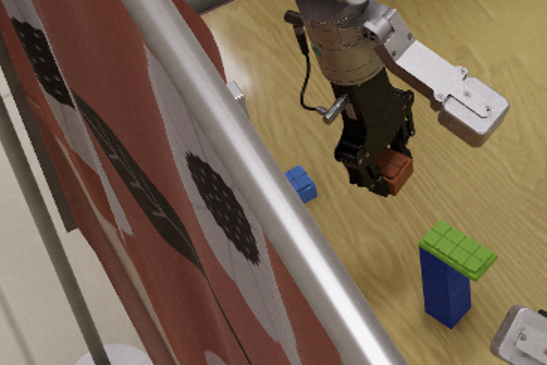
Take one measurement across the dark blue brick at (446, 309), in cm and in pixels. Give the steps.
True size ≈ 4.4 cm
Edges: (424, 312), (470, 306)
Size in pixels = √((470 − 424)² + (312 − 306)²) = 46 px
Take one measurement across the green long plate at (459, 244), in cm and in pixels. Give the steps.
True size ≈ 6.2 cm
Edges: (428, 231), (487, 269)
Size in pixels = √((487 − 428)² + (269 − 231)²) = 70 px
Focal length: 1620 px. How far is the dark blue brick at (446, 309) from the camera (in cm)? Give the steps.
Depth = focal length × true size ÷ size in pixels = 1620 × 4.4 ÷ 46 = 155.0 cm
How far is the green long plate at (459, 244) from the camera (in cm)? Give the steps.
Depth = focal length × true size ÷ size in pixels = 1620 × 6.2 ÷ 70 = 143.5 cm
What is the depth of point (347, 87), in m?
1.350
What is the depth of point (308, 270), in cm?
56.5
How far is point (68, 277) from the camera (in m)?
2.157
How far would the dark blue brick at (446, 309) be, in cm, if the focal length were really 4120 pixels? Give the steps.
Depth = focal length × true size ÷ size in pixels = 4120 × 4.4 ÷ 46 = 394.1 cm
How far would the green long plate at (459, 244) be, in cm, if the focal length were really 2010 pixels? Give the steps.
Depth = focal length × true size ÷ size in pixels = 2010 × 6.2 ÷ 70 = 178.0 cm
